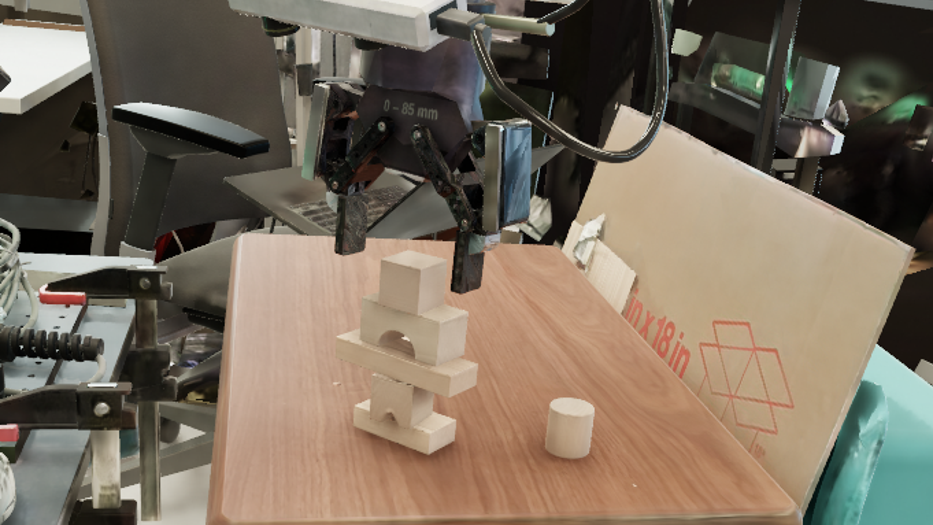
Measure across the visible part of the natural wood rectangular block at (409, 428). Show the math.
Actual span ≈ 6.6 cm
Opposite edges: (353, 417), (454, 438)
Span in pixels = √((454 − 353)² + (438 − 417)²) = 103 px
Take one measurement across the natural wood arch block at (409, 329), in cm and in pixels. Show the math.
Actual span ≈ 6.8 cm
Opposite edges: (360, 320), (465, 340)
Span in pixels = √((465 − 360)² + (340 − 320)²) = 107 px
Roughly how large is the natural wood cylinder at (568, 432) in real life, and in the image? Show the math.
Actual span ≈ 3.8 cm
Opposite edges: (565, 457), (573, 399)
Span in pixels = √((573 − 565)² + (457 − 399)²) = 59 px
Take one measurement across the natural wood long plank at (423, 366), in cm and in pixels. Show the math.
Actual span ≈ 9.5 cm
Opposite edges: (336, 338), (475, 384)
Span in pixels = √((475 − 336)² + (384 − 338)²) = 146 px
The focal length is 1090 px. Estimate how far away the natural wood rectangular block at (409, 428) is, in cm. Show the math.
Depth = focal length × actual span ÷ span in pixels = 1090 × 6.6 ÷ 103 = 69.8 cm
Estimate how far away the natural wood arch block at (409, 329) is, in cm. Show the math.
Depth = focal length × actual span ÷ span in pixels = 1090 × 6.8 ÷ 107 = 69.3 cm
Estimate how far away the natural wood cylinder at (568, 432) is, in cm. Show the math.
Depth = focal length × actual span ÷ span in pixels = 1090 × 3.8 ÷ 59 = 70.2 cm
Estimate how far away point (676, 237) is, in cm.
97.3
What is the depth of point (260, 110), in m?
2.049
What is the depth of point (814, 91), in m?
1.928
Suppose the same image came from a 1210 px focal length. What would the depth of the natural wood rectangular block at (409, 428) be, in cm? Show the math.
Depth = focal length × actual span ÷ span in pixels = 1210 × 6.6 ÷ 103 = 77.5 cm
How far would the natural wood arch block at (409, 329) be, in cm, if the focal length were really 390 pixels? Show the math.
Depth = focal length × actual span ÷ span in pixels = 390 × 6.8 ÷ 107 = 24.8 cm
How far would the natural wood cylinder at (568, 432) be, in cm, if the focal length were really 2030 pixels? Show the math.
Depth = focal length × actual span ÷ span in pixels = 2030 × 3.8 ÷ 59 = 130.7 cm
